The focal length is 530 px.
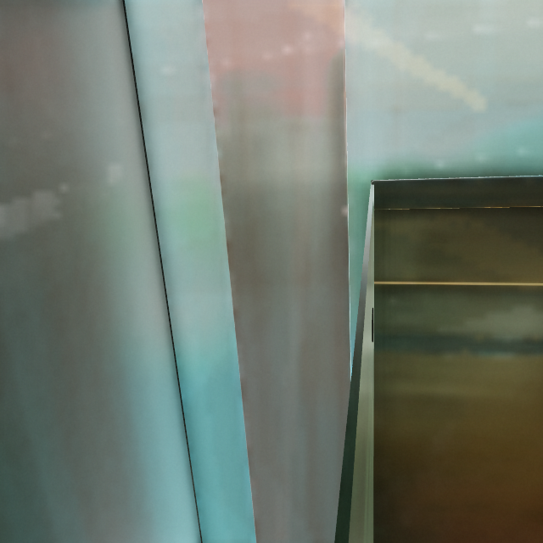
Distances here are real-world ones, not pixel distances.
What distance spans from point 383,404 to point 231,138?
4.25 inches

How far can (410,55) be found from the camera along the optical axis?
0.549 feet

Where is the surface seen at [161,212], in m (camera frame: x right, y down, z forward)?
(-0.042, -0.023, 0.203)

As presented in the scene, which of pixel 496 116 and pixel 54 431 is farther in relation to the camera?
pixel 496 116

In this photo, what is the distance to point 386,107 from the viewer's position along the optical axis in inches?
6.85

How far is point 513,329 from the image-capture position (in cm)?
17.3

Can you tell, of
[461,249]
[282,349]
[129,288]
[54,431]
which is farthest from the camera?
[282,349]

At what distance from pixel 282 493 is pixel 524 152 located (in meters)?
0.171

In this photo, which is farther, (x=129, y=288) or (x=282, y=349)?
(x=282, y=349)

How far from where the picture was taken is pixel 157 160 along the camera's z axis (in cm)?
19.6

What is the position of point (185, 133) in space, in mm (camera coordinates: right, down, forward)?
(-31, -50, 190)

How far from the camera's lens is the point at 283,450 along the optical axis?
22.8 centimetres

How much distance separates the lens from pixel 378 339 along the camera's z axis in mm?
181

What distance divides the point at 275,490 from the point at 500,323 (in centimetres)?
12.6

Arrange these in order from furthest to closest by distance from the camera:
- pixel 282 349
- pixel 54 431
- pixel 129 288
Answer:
pixel 282 349 > pixel 129 288 > pixel 54 431

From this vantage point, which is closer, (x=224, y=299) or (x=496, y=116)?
(x=496, y=116)

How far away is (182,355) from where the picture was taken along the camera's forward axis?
224 millimetres

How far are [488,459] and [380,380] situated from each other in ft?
0.158

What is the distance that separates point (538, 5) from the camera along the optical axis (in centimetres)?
15.6

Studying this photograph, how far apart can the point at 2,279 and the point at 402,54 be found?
0.134 metres

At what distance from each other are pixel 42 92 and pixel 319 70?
8.5 cm

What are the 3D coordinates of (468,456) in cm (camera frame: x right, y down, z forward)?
(7.0, 6.6, 18.8)

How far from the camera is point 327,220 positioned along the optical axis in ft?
0.618
